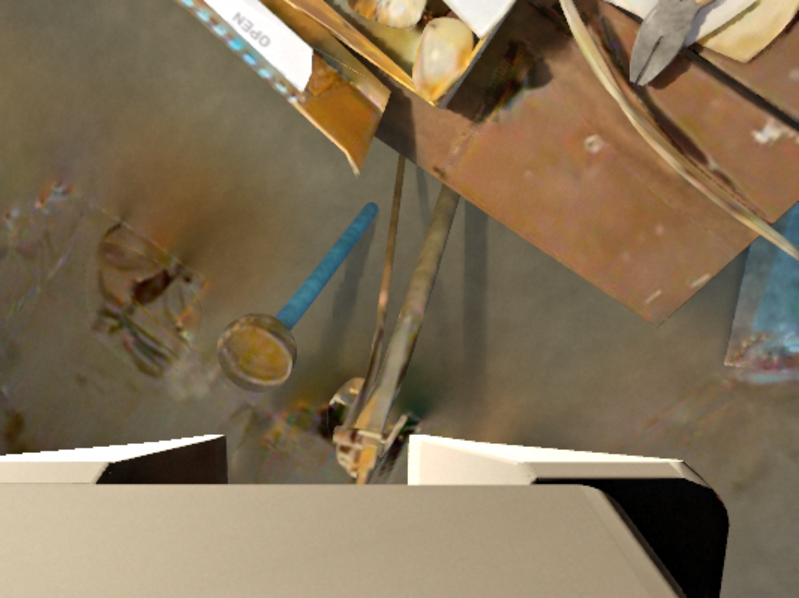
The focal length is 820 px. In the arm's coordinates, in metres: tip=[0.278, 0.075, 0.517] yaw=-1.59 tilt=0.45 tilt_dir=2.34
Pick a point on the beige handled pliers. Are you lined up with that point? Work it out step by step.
Beige handled pliers: pixel (657, 24)
Going straight down, the gripper lands at: (541, 3)
Gap right in the image ≈ 0.068 m
Gap up in the image ≈ -0.002 m
Image right, in the arm's axes = (cos(yaw), sin(yaw)) = (cos(-1.59), sin(-1.59)) = (-0.019, -1.000)
Image up, in the arm's axes = (-sin(yaw), cos(yaw)) = (1.000, -0.019)
Move = gap right × image right + gap up × image up = 0.068 × (-0.019, -1.000) + (-0.002) × (1.000, -0.019) = (-0.003, -0.068) m
Goal = tip + move = (0.278, 0.075) + (-0.003, -0.068) = (0.275, 0.007) m
Length of the move = √((-0.003)² + (-0.068)²) = 0.068 m
Lined up (within 0.02 m)? 0.068 ≥ 0.02, so no
